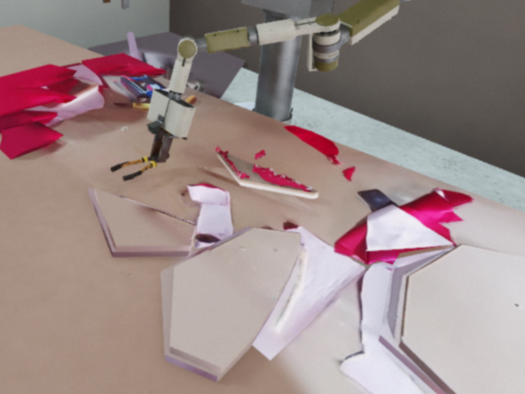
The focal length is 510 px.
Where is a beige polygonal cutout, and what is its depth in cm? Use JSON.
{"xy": [241, 279], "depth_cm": 102.9}
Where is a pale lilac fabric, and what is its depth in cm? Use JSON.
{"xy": [325, 264], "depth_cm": 113.0}
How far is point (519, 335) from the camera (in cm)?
94.5
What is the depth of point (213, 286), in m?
1.008
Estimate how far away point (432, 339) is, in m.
0.924
